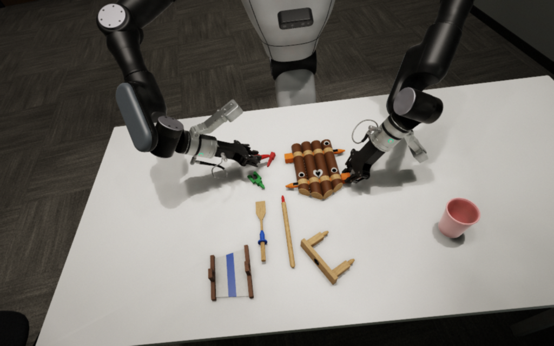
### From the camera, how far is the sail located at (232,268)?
72.8 centimeters

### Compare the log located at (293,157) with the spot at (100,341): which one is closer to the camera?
the spot at (100,341)

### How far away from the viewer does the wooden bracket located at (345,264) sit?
69.6 centimeters

